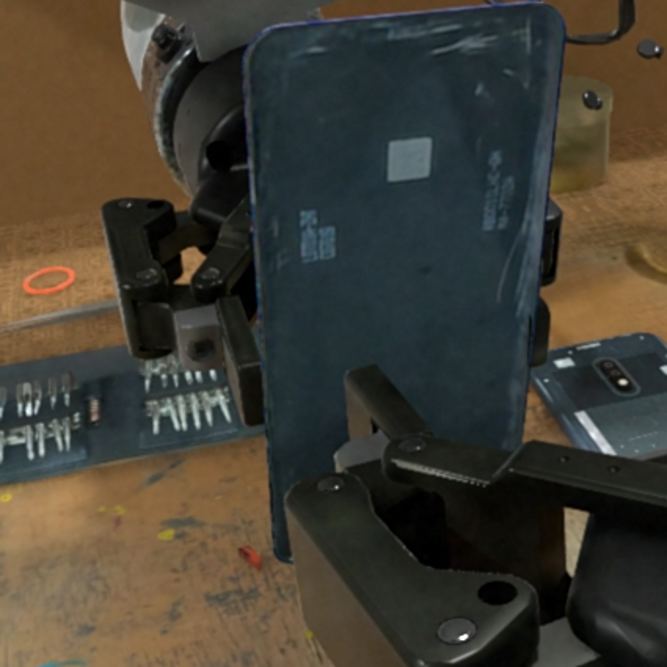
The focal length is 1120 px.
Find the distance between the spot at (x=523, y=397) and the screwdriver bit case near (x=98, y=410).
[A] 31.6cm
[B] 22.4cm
A

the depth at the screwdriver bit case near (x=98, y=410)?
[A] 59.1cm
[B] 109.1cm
A

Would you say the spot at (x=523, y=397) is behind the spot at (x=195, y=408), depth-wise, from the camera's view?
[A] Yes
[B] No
B

